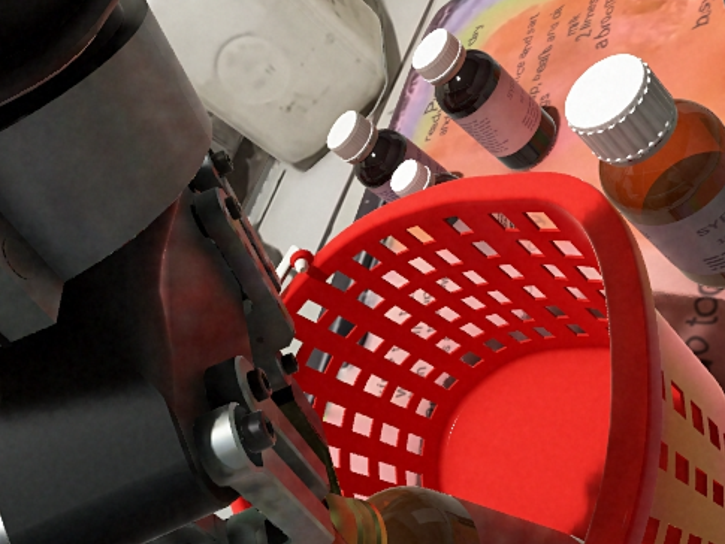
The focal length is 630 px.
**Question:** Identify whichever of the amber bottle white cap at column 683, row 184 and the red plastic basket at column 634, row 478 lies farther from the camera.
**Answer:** amber bottle white cap

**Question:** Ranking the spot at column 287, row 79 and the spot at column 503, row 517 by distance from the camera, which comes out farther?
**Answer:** spot at column 287, row 79

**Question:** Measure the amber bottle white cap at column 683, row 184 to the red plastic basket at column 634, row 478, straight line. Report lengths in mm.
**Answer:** 126

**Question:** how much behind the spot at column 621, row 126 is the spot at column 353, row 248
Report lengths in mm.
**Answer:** 70

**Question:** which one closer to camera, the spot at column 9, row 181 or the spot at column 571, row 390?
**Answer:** spot at column 9, row 181

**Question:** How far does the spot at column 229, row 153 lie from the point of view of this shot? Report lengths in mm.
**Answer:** 1446

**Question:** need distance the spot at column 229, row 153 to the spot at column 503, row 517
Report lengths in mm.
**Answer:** 1327

